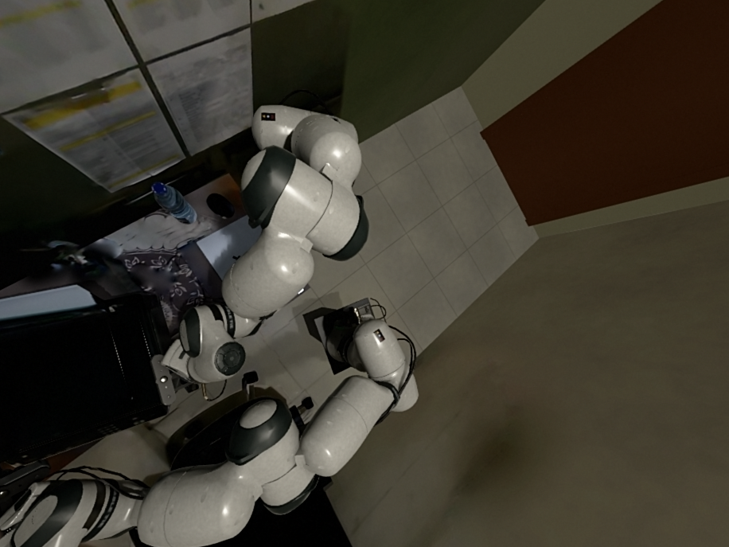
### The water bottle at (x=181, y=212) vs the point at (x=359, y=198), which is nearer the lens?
the point at (x=359, y=198)

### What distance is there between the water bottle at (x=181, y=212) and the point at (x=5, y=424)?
60.9 cm

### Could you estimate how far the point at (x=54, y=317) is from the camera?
56.4 cm

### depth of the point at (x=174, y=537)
35.7 cm

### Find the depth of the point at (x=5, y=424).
49.8 cm

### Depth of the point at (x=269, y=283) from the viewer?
37.1 cm

